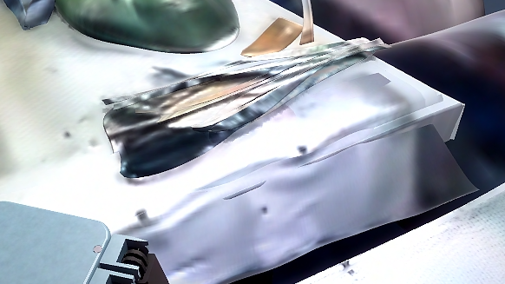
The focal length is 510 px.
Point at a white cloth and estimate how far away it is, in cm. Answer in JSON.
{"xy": [197, 255], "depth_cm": 50.6}
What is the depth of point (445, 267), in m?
0.463
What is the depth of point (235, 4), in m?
0.855
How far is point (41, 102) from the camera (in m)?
0.609
